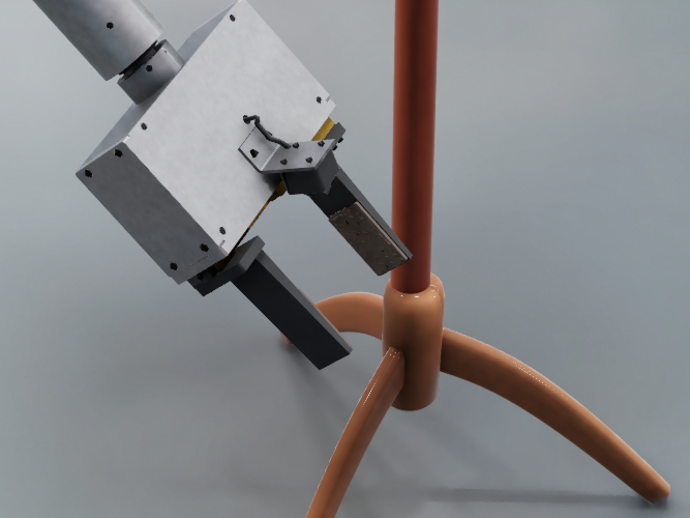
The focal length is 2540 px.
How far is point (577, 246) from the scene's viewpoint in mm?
2451

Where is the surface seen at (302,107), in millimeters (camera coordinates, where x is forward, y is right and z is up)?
(1422, -24, 85)

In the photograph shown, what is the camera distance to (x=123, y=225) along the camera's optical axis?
1.355 m

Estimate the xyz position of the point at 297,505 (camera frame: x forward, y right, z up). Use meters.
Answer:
(2.181, -0.041, -0.210)

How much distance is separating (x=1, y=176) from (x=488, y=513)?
66.0 centimetres

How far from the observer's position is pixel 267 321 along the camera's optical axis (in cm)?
236.6

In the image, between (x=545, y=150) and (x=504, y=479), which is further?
(x=545, y=150)

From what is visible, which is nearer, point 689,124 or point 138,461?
point 138,461

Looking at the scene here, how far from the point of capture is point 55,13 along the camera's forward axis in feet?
4.452

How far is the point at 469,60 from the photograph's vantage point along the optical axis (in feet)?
8.826

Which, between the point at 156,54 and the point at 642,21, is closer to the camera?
the point at 156,54

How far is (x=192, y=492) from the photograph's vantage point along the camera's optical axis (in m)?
2.193

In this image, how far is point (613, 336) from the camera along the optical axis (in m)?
2.350

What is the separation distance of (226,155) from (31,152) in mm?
1227

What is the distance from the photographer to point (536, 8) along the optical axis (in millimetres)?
2765

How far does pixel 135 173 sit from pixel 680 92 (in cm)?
140.0

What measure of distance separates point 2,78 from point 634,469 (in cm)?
87.2
